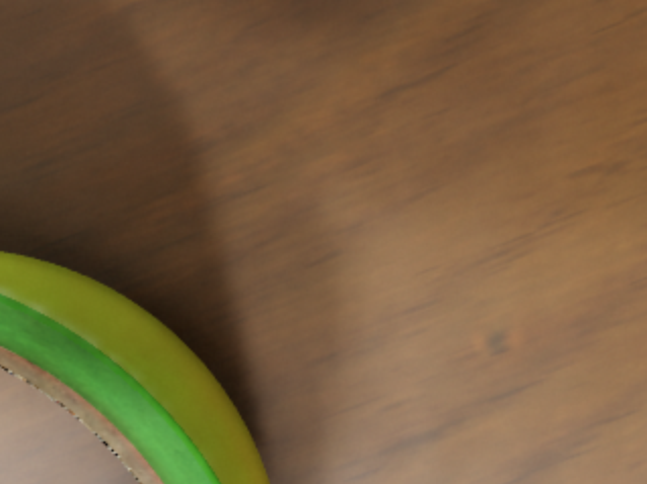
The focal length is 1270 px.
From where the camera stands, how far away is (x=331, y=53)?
168 mm

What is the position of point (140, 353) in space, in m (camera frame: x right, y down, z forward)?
(-0.019, 0.012, 0.134)

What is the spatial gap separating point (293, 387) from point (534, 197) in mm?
41

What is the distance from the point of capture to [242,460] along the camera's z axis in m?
0.143

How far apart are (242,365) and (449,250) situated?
3.1cm

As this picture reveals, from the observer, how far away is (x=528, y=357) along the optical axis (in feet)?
0.557

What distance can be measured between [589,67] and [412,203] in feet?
0.095

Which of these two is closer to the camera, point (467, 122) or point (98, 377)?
point (98, 377)

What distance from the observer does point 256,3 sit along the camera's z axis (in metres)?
0.168

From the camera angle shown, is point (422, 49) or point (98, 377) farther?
point (422, 49)

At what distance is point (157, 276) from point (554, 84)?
58 mm

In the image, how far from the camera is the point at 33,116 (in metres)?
0.167

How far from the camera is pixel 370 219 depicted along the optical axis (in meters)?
0.169

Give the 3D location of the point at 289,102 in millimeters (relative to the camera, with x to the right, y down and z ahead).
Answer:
(-5, -19, 168)

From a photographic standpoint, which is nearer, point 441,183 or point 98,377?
point 98,377

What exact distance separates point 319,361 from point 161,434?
52 mm

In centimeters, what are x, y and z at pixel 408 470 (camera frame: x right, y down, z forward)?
(1.1, 3.0, 17.0)

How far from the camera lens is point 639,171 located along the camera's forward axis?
0.557 ft

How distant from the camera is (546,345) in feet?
0.557

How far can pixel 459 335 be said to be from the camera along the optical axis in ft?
0.556
